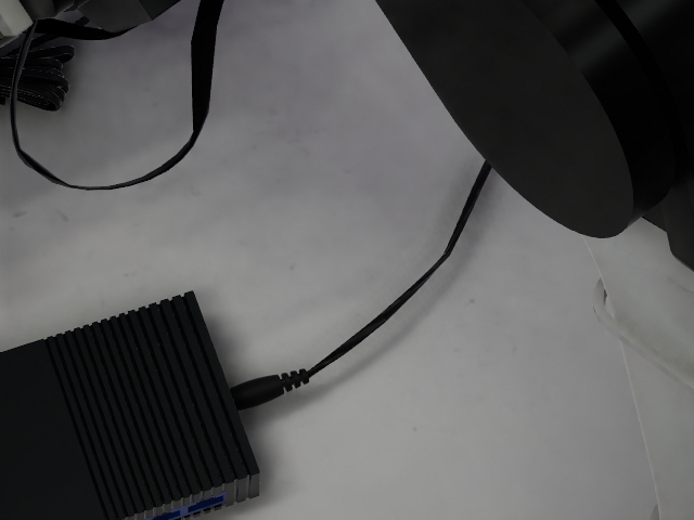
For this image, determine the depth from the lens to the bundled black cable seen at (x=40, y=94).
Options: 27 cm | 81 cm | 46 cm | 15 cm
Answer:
81 cm
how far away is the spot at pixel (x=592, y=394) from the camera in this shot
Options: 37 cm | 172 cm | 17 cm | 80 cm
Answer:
80 cm
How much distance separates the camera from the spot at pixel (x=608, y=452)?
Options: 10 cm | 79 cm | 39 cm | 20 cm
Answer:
79 cm
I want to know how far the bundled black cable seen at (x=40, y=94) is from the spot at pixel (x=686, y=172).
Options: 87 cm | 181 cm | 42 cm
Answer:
42 cm
